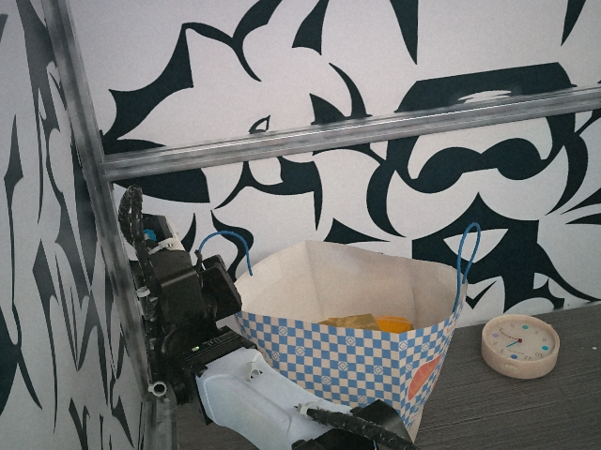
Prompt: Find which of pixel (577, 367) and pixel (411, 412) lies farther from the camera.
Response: Pixel (577, 367)

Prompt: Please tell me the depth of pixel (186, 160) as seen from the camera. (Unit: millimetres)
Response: About 1011 millimeters

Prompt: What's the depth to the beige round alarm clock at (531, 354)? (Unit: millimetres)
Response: About 1132 millimeters

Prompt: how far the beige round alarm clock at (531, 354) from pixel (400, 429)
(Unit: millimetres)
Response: About 711 millimeters

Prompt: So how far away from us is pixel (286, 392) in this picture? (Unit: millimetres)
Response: About 559 millimeters

